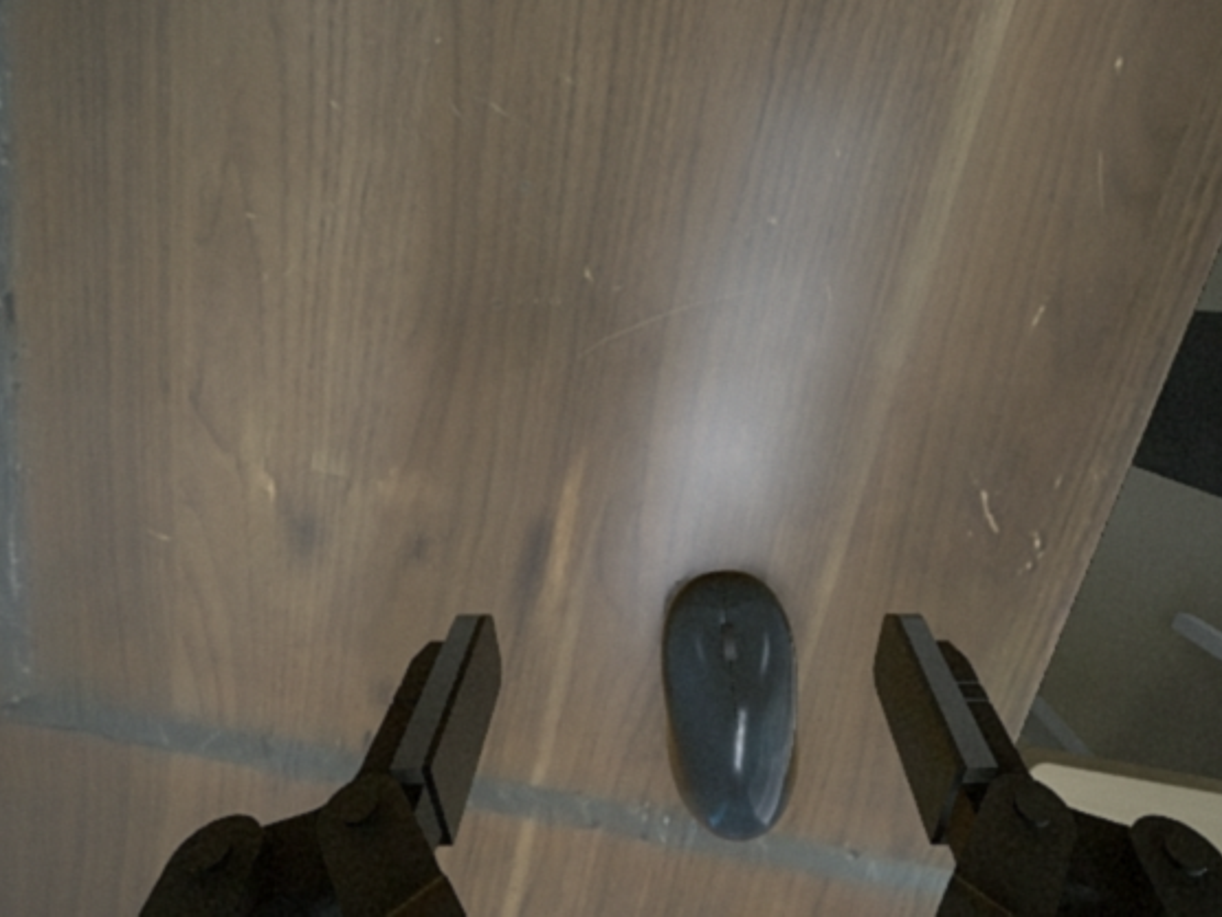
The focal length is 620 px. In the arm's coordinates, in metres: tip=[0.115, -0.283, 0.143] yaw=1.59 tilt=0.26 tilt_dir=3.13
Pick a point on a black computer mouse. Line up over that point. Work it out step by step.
Black computer mouse: pixel (717, 735)
Where the gripper would land: (678, 474)
Gap right in the picture ≈ 0.015 m
Gap up in the picture ≈ -0.094 m
Picture right, in the arm's axes = (cos(yaw), sin(yaw)) = (cos(1.59), sin(1.59)) = (-0.019, 1.000)
Picture up, in the arm's axes = (-sin(yaw), cos(yaw)) = (-1.000, -0.019)
Move = gap right · picture right + gap up · picture up = 0.015 · (-0.019, 1.000) + (-0.094) · (-1.000, -0.019) = (0.094, 0.017) m
New position = tip + move = (0.115, -0.283) + (0.094, 0.017) = (0.209, -0.266) m
Distance to move = √(0.094² + 0.017²) = 0.096 m
Lined up before moving (within 0.02 m)? 0.096 ≥ 0.02, so no
